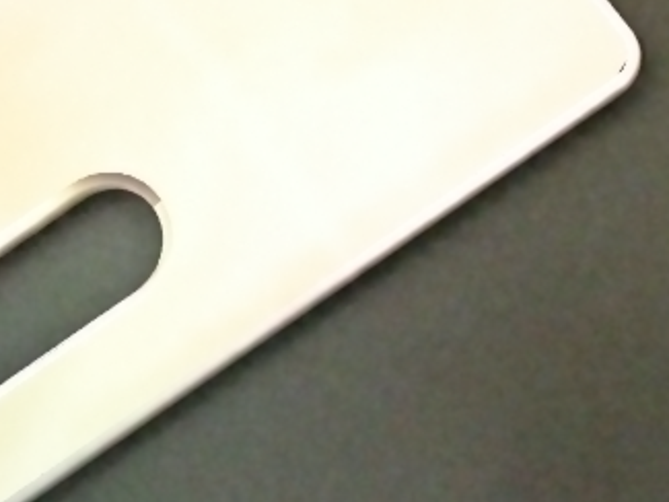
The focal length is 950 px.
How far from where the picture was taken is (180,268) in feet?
0.62

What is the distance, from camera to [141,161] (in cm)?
19.5

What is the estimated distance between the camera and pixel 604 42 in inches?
6.97

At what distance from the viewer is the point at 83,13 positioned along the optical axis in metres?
0.20

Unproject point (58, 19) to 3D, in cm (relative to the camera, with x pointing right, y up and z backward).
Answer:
(-5.6, 4.7, -20.6)

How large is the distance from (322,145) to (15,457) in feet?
0.27

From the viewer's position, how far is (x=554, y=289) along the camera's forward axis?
175mm

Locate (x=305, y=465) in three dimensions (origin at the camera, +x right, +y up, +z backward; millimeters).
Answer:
(-5, -40, -180)

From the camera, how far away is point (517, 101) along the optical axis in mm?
179

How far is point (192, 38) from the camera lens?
7.80 inches

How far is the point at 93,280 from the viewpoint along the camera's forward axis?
0.20 metres

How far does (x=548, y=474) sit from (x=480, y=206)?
0.171ft

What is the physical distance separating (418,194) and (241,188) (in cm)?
3.5

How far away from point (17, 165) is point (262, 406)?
0.07 metres

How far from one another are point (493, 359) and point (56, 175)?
3.71 inches

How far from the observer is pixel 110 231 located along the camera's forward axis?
0.657 feet

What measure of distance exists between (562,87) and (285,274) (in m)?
0.06

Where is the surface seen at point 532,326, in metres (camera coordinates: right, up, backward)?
(0.037, -0.014, -0.175)
